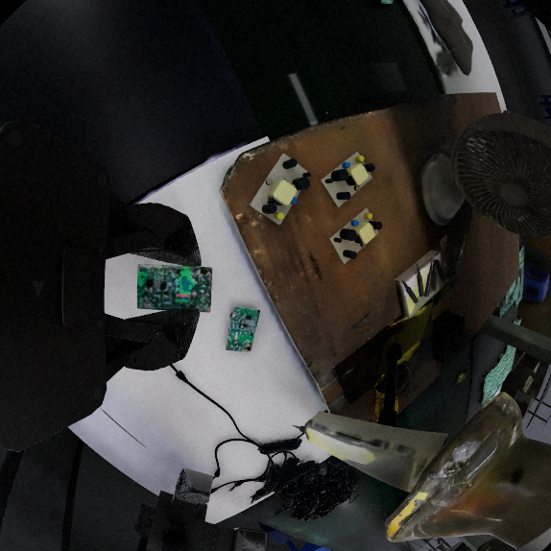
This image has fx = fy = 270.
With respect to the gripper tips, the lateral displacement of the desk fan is 30.6 centimetres to the right.
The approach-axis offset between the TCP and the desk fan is 2.6 centimetres.
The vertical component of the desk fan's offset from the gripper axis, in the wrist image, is 10.5 centimetres up.
